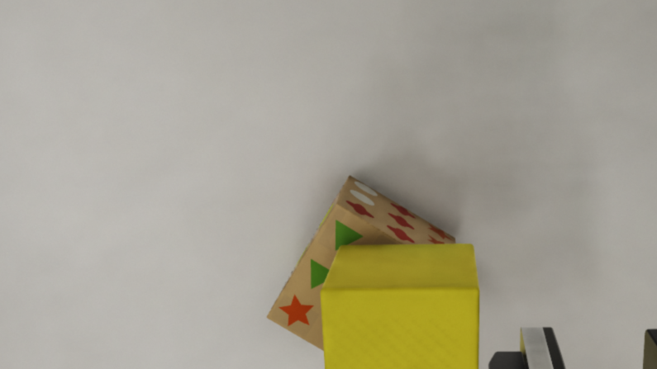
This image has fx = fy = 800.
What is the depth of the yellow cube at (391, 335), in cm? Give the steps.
Real size: about 4.9 cm
Edges: (323, 335), (479, 335)
Size in the image = 479 - 323 = 156 px
Depth = focal length * real size / size in the image = 800 * 4.9 / 156 = 25.1 cm
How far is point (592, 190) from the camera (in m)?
0.337
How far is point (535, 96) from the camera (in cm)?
32.6
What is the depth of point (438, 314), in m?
0.248
